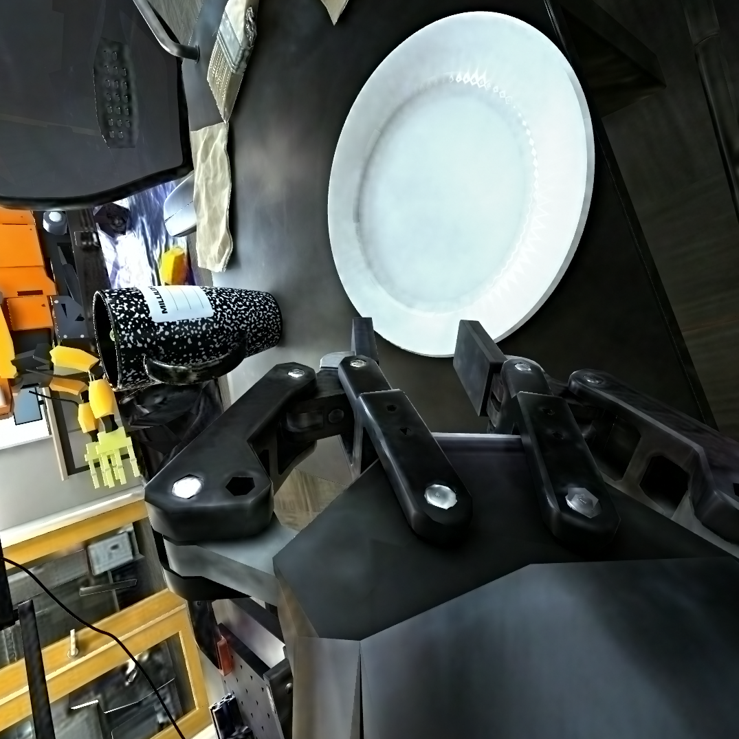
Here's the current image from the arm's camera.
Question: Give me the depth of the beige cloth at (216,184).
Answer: About 468 mm.

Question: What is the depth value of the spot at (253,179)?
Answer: About 414 mm.

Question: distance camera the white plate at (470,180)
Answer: About 238 mm.

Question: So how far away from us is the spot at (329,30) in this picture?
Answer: About 298 mm.

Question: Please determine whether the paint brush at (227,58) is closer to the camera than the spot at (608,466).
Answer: Nope.

